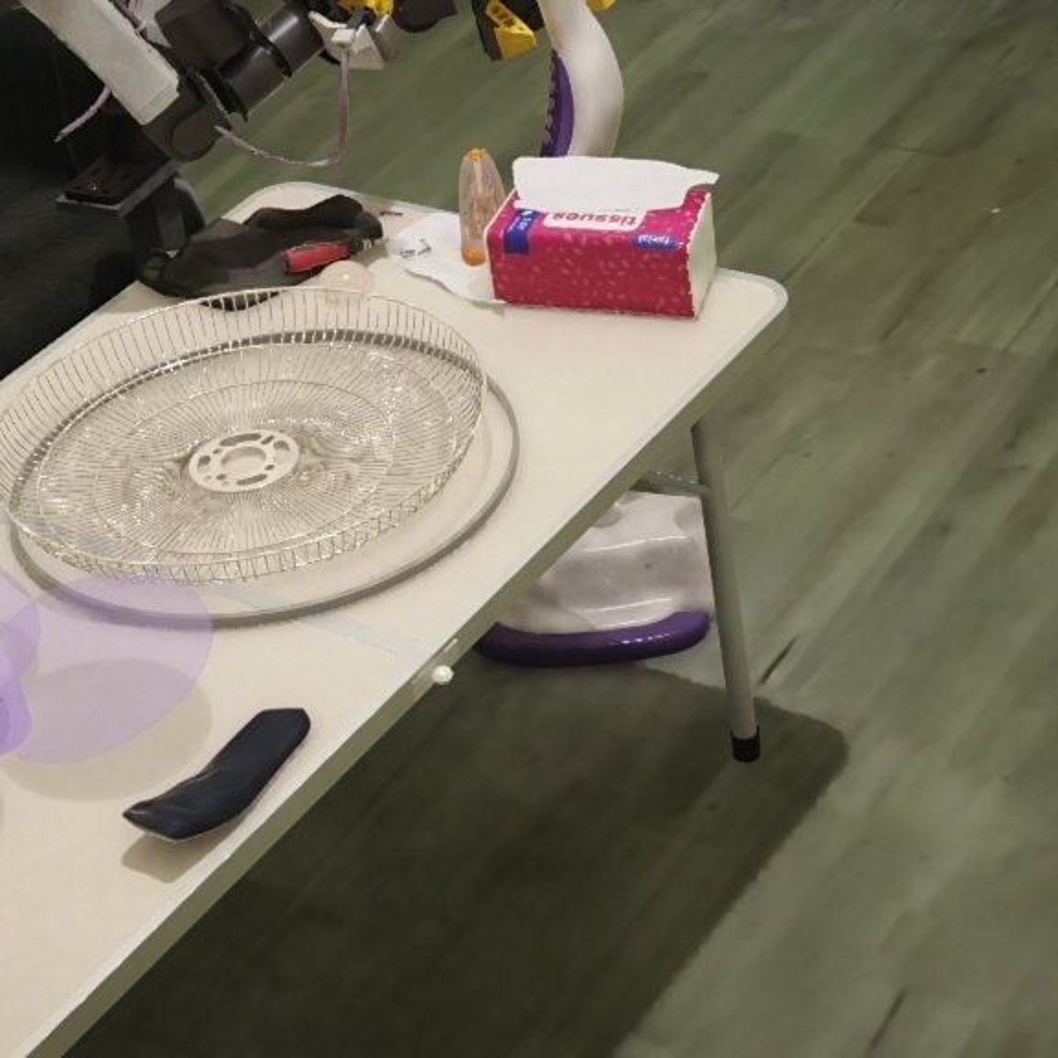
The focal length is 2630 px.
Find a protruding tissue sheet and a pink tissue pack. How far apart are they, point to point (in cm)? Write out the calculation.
Protruding tissue sheet: pixel (652, 188), depth ≈ 241.0 cm
Pink tissue pack: pixel (662, 267), depth ≈ 237.3 cm
Gap across the image ≈ 7.6 cm
Depth gap = 241.0 - 237.3 = 3.7 cm
Distance = sqrt(gap across the image^2 + depth gap^2) = sqrt(7.6^2 + 3.7^2) = 8.5 cm
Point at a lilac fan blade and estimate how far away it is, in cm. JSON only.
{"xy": [136, 625], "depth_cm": 203.0}
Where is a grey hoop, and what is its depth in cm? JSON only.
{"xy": [450, 542], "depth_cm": 214.7}
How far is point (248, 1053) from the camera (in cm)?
247.8
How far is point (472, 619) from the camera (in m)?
2.082
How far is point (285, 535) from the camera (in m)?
2.212
